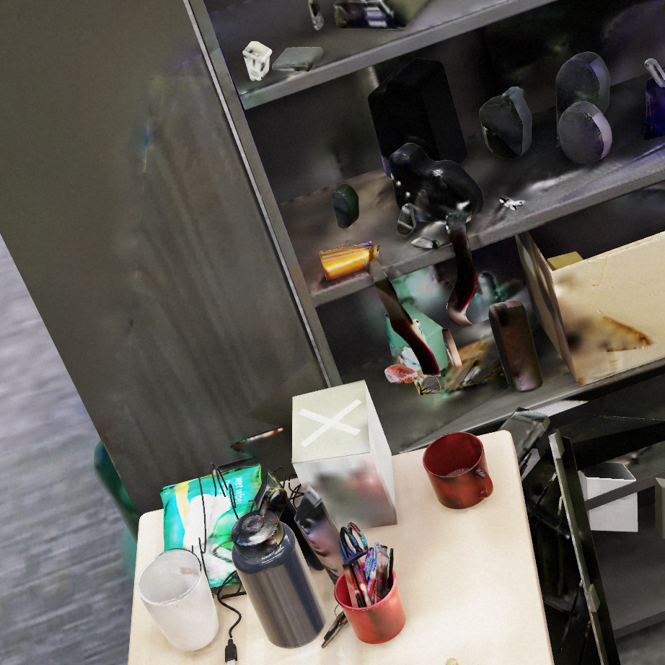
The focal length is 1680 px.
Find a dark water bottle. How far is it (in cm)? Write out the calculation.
Position in the image: (301, 623)
Edges: (251, 602), (311, 575)
Apparent span = √((311 - 251)² + (602 - 575)²) = 66 px
Real span ≈ 9.0 cm
Depth = focal length · real span / apparent span = 1680 · 9.0 / 66 = 229.1 cm
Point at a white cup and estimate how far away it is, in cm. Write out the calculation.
Position in the image: (169, 598)
Edges: (157, 556), (206, 645)
Apparent span = √((206 - 157)² + (645 - 556)²) = 102 px
Real span ≈ 14.4 cm
Depth = focal length · real span / apparent span = 1680 · 14.4 / 102 = 237.2 cm
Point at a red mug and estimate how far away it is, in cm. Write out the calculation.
Position in the image: (457, 468)
Edges: (446, 434), (470, 506)
Apparent span = √((470 - 446)² + (506 - 434)²) = 76 px
Real span ≈ 11.5 cm
Depth = focal length · real span / apparent span = 1680 · 11.5 / 76 = 254.2 cm
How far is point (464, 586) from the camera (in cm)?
235.8
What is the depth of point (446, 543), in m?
2.429
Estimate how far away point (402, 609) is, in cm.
231.6
